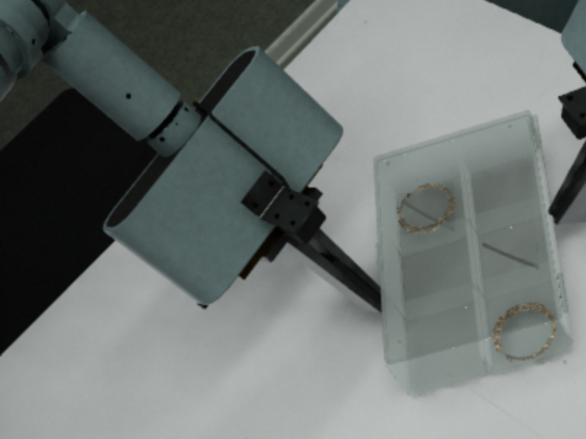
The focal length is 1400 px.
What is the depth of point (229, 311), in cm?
106.4
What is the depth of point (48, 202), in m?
1.491
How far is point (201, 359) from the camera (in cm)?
104.5
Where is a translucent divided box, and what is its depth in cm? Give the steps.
Pixel: (482, 269)
Edge pixels: (379, 268), (556, 239)
Size in the image = √((556 − 379)² + (268 − 239)²) = 179 px
True size ≈ 12.6 cm
Depth = focal length × true size / size in the image = 1400 × 12.6 / 179 = 98.5 cm
